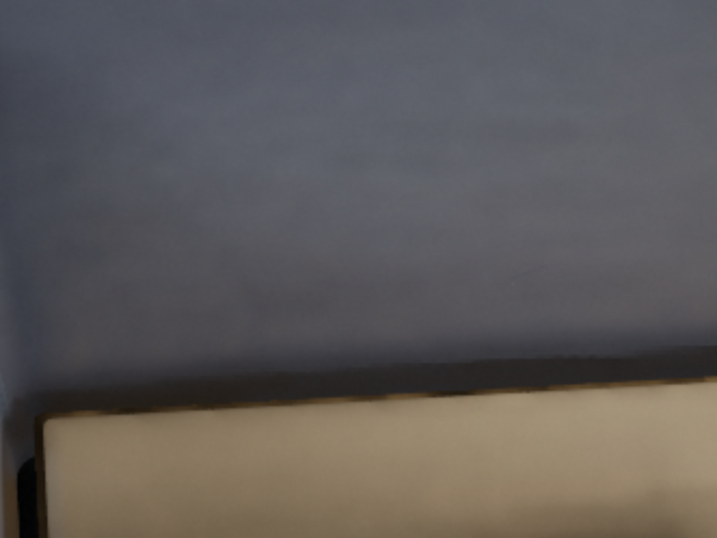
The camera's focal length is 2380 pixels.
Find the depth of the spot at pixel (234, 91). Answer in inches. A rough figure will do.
13 in
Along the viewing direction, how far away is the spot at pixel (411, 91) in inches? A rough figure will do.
13 in
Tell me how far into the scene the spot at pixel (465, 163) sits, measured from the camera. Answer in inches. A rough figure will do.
14 in
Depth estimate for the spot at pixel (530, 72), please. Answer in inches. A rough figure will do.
13 in
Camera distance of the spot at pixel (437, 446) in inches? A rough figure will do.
19 in
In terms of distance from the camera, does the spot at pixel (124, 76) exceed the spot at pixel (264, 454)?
no
